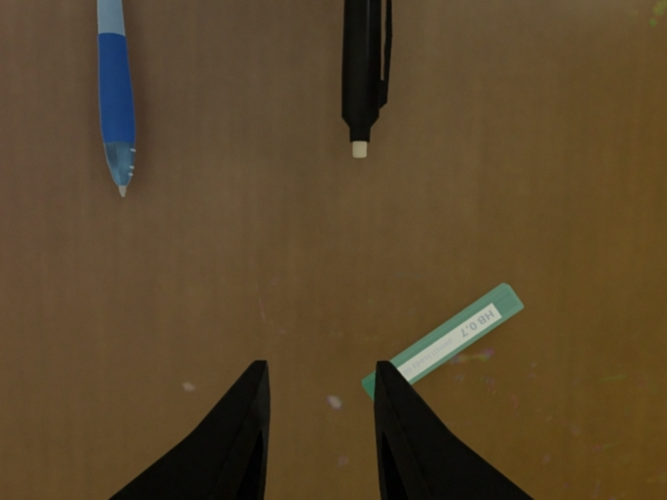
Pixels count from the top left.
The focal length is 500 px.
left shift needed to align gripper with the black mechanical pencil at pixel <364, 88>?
No.

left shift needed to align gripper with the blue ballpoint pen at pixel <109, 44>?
Yes.

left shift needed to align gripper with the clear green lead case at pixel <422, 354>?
No.

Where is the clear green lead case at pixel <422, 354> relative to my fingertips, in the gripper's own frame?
Right: 37 mm, down: 42 mm, forward: 58 mm.

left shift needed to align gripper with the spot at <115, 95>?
Yes.

